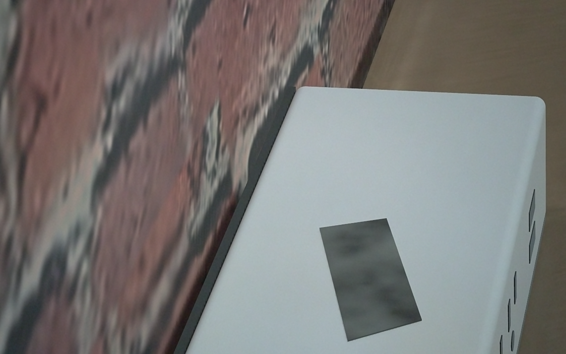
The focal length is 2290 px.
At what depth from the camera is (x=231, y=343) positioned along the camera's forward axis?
54.1cm

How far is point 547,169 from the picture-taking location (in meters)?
0.686

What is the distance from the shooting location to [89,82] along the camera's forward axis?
1.711 ft

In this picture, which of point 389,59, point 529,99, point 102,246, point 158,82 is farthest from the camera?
point 389,59

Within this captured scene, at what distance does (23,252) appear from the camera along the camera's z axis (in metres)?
0.481

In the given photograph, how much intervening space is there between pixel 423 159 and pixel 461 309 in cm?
7.4

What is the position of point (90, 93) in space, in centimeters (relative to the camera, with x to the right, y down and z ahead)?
(-4.4, -1.9, 52.3)

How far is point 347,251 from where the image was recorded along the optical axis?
0.573 meters

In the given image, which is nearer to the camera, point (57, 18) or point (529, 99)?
point (57, 18)

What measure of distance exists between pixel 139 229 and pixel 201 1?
78 mm

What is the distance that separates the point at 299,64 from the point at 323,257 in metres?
0.178

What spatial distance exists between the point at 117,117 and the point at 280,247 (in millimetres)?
59

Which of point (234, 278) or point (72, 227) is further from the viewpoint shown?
point (234, 278)

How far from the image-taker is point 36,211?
1.602 ft

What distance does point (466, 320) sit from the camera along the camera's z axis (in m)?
0.544

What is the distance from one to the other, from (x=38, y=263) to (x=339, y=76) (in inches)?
12.61

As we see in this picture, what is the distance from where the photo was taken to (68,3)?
1.650 feet

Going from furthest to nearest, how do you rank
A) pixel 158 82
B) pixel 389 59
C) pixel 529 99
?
pixel 389 59, pixel 529 99, pixel 158 82

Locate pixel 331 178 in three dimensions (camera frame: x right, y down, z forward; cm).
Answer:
(1.3, 0.0, 60.6)

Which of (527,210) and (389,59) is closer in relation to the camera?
(527,210)

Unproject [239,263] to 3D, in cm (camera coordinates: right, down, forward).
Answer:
(-1.1, 2.2, 57.2)

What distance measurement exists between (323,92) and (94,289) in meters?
0.136

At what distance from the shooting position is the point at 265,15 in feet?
2.271
